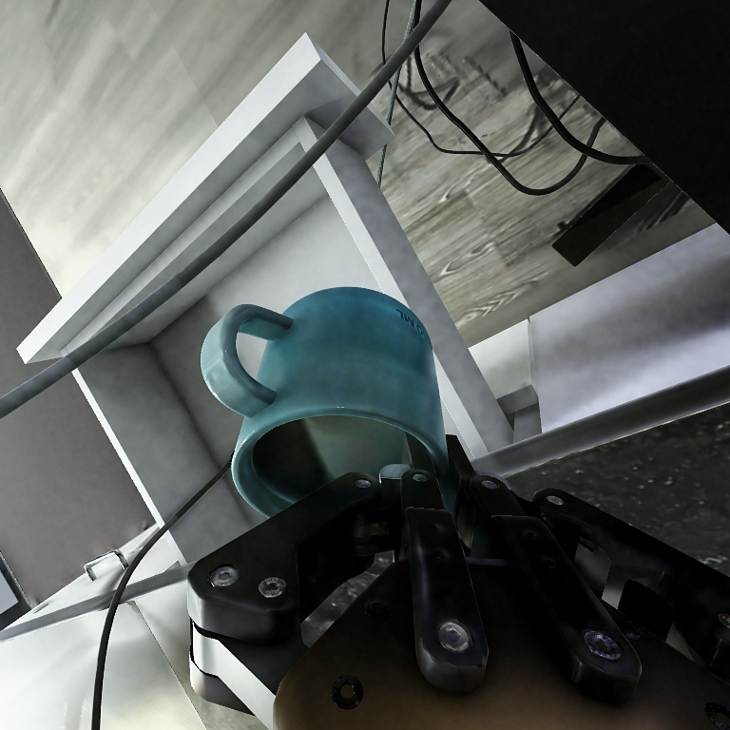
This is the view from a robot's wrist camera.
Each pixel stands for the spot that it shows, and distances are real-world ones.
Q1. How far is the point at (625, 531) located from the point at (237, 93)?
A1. That's roughly 54.6 inches.

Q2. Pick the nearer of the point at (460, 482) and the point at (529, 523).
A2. It's the point at (529, 523).

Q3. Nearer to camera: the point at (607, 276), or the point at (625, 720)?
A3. The point at (625, 720) is nearer the lens.

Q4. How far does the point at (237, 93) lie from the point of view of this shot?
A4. Roughly 44.4 inches from the viewpoint.

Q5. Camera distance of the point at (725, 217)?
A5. Roughly 9.3 inches.

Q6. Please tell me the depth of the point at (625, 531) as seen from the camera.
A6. Its depth is about 4.1 inches.

